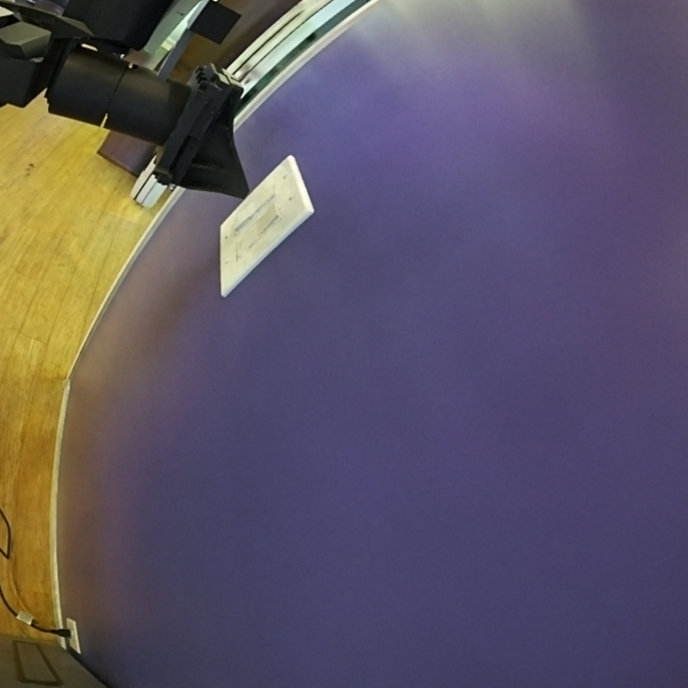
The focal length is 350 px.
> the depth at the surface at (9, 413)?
roughly 79.7 cm
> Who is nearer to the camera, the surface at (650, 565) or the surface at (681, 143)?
the surface at (650, 565)
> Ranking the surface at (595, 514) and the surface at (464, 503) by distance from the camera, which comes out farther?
the surface at (464, 503)
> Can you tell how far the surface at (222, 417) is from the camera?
roughly 26.4 cm
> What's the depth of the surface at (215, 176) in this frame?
roughly 28.0 cm
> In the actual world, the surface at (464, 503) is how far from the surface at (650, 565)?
roughly 8.5 cm
